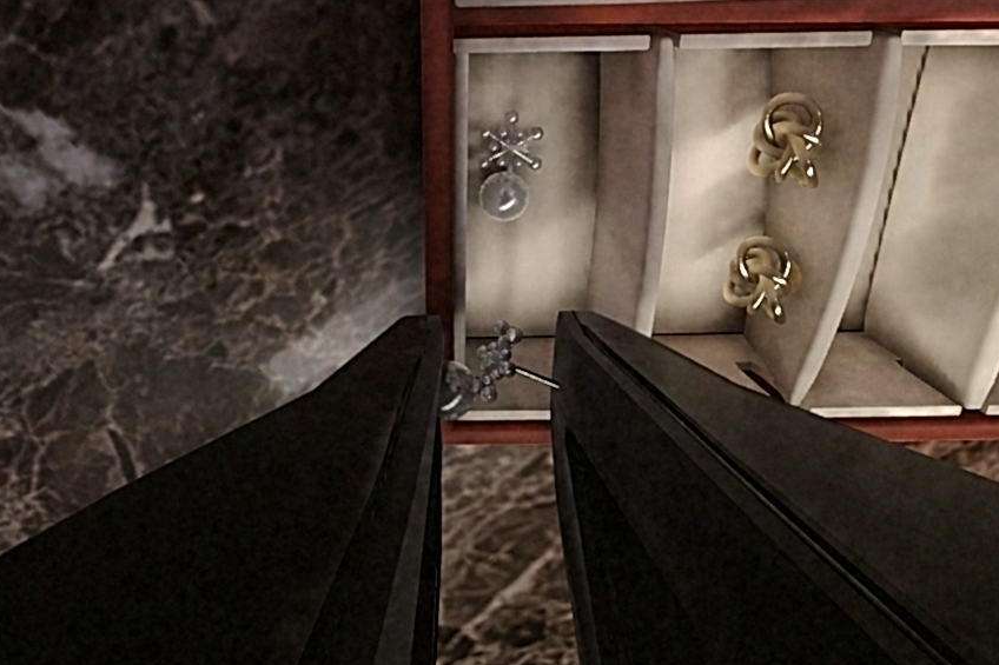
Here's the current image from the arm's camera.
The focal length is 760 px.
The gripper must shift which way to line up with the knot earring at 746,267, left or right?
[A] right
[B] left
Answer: A
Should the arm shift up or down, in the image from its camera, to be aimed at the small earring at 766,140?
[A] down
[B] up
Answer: B
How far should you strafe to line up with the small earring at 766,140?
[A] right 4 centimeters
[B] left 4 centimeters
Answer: A
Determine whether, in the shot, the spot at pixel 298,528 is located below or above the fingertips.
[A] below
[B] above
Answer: A
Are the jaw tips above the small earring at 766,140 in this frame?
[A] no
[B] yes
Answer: A
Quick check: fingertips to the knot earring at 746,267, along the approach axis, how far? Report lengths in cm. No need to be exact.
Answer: 2 centimeters.
